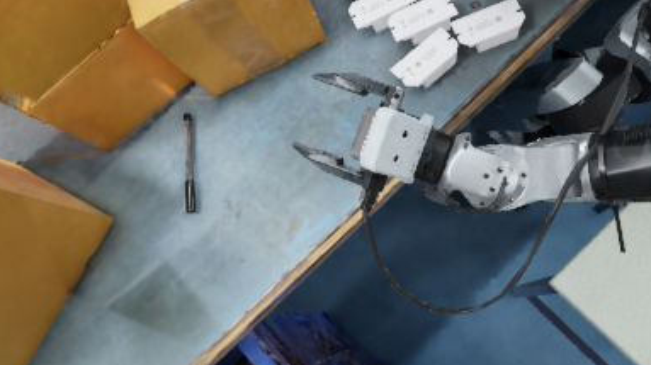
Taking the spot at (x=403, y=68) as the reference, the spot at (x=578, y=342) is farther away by 0.399m.
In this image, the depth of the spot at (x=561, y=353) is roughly 1.073m.
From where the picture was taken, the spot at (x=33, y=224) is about 0.506m away.
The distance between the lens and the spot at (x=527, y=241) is 1.167m.
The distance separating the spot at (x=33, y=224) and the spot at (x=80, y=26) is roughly 0.221m.
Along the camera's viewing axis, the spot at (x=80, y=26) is 0.489m out.
